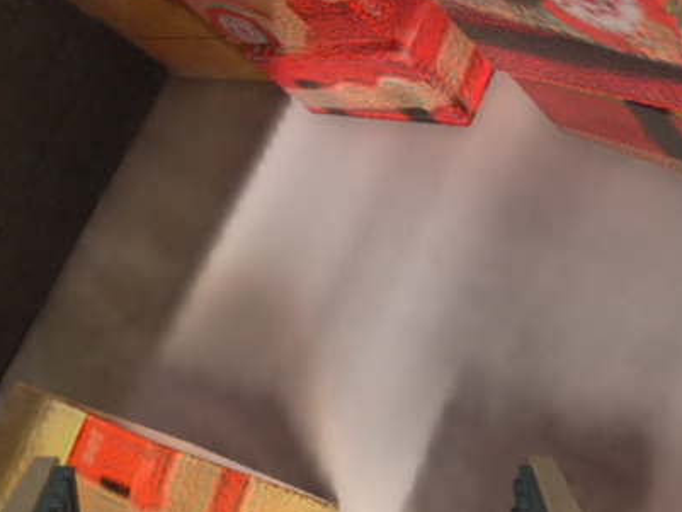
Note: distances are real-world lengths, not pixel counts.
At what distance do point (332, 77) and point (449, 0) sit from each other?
155mm

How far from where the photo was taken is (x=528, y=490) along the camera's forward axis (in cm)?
15.1

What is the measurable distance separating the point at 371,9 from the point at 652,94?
0.459 feet

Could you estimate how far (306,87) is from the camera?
48.1 centimetres

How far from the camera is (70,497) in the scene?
154mm

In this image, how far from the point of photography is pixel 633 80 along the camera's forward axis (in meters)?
0.30

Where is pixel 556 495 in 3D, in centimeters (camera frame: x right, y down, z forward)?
(3.5, 3.9, 14.8)

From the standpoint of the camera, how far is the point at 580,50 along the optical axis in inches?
11.66

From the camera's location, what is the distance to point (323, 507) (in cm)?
37.9

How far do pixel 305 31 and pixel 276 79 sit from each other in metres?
0.07

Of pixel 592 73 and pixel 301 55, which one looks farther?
pixel 301 55

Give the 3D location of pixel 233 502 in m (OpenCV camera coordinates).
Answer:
(-0.041, 0.093, 0.341)

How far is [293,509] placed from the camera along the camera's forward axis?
1.202ft

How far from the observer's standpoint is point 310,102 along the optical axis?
0.50 m

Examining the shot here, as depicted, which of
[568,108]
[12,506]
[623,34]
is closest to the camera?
[12,506]

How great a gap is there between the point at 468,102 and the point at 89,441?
229 mm

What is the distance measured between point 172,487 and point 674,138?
0.21 m

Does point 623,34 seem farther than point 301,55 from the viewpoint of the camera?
No

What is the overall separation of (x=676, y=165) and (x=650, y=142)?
17 millimetres

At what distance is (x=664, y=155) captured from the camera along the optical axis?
344 millimetres

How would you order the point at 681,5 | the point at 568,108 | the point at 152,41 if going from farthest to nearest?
the point at 152,41 > the point at 568,108 > the point at 681,5

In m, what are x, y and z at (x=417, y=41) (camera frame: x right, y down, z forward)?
(0.034, -0.094, 0.400)

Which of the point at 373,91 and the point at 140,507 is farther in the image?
the point at 373,91
